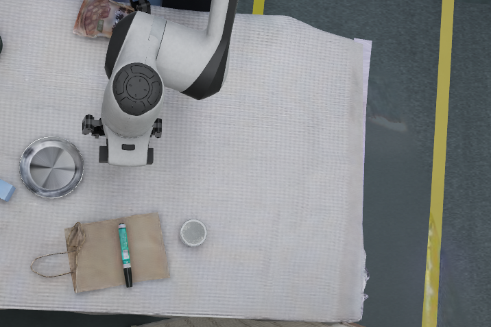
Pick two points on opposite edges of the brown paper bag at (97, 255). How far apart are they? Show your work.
Physical span ≈ 14.5 cm
Edges: (92, 222), (103, 288)
Span in the image = √((103 - 92)² + (288 - 222)²) = 67 px
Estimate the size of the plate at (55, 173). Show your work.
Physical span ≈ 13.8 cm
Edges: (28, 189), (73, 144)
Span in the image = √((73 - 28)² + (189 - 144)²) = 64 px
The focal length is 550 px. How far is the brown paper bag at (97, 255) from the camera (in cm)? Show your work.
Distance from the camera = focal length · physical span / span in the image = 550 · 14.5 / 67 = 119.0 cm
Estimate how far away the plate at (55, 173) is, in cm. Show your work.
Distance from the camera = focal length · physical span / span in the image = 550 · 13.8 / 64 = 118.6 cm
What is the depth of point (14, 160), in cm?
118.8
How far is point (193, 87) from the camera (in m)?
0.83
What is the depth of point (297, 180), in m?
1.27
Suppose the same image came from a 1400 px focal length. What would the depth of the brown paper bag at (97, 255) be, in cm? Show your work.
Distance from the camera = focal length · physical span / span in the image = 1400 · 14.5 / 67 = 303.0 cm
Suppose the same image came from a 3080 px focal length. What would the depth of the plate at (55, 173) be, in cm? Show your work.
Distance from the camera = focal length · physical span / span in the image = 3080 · 13.8 / 64 = 664.1 cm
